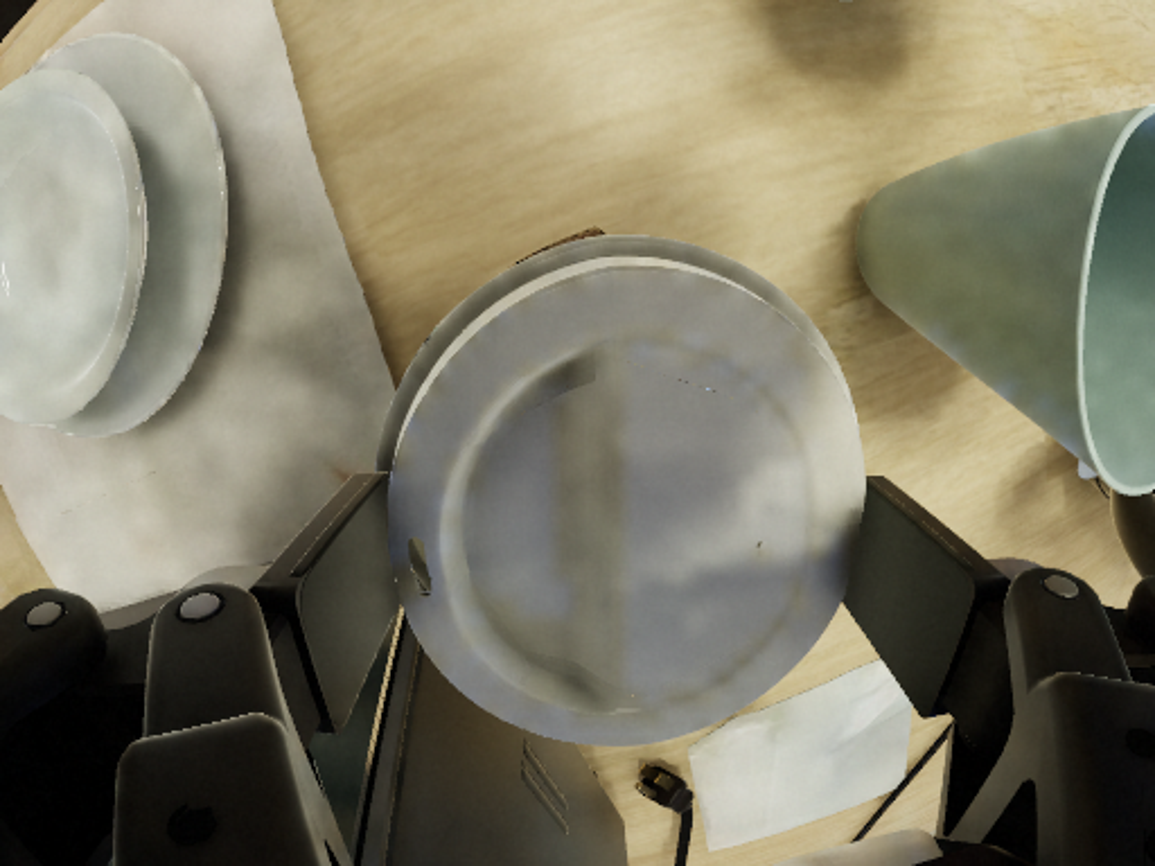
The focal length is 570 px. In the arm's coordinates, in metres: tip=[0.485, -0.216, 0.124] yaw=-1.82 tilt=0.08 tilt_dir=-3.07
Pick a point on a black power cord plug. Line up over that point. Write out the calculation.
Black power cord plug: at (657, 788)
Spot straight below the gripper: (593, 363)
Offset right in the image ~ 0.039 m
Offset up in the image ~ -0.237 m
Image right, in the arm's axes = (cos(yaw), sin(yaw)) = (cos(-1.82), sin(-1.82)) = (-0.247, -0.969)
Image up, in the arm's axes = (-sin(yaw), cos(yaw)) = (0.969, -0.247)
Move = offset right * image right + offset up * image up = 0.039 * (-0.247, -0.969) + (-0.237) * (0.969, -0.247) = (-0.239, 0.021) m
Target = tip + move = (0.485, -0.216) + (-0.239, 0.021) = (0.246, -0.195) m
Length of the move = sqrt((-0.239)**2 + 0.021**2) = 0.240 m
Lined up to begin with (within 0.02 m)? 0.240 >= 0.02, so no
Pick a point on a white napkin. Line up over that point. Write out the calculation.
White napkin: at (820, 763)
Spot straight below the gripper: (593, 363)
Offset right in the image ~ 0.148 m
Offset up in the image ~ -0.254 m
Image right, in the arm's axes = (cos(yaw), sin(yaw)) = (cos(-1.82), sin(-1.82)) = (-0.247, -0.969)
Image up, in the arm's axes = (-sin(yaw), cos(yaw)) = (0.969, -0.247)
Move = offset right * image right + offset up * image up = 0.148 * (-0.247, -0.969) + (-0.254) * (0.969, -0.247) = (-0.283, -0.081) m
Target = tip + move = (0.485, -0.216) + (-0.283, -0.081) = (0.202, -0.297) m
Length of the move = sqrt((-0.283)**2 + (-0.081)**2) = 0.294 m
Lined up to begin with (within 0.02 m)? 0.294 >= 0.02, so no
